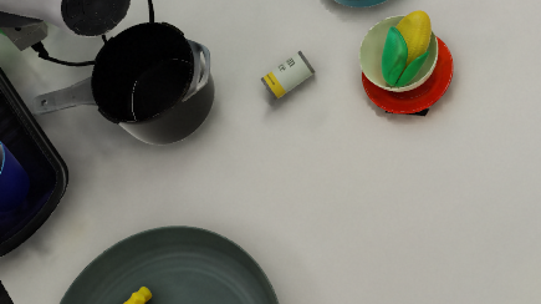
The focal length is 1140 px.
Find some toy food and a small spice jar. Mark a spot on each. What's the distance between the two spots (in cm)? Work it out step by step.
Toy food: pixel (394, 39), depth ≈ 113.4 cm
Small spice jar: pixel (274, 84), depth ≈ 119.2 cm
Offset across the image ≈ 13.1 cm
Depth offset = 119.2 − 113.4 = 5.8 cm
Straight-line distance = √(offset across the image² + depth offset²) = √(13.1² + 5.8²) = 14.3 cm
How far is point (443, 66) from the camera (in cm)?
116.3
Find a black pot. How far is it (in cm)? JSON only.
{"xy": [162, 106], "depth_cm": 124.8}
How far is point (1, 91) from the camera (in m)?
1.318
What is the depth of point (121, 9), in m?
1.068
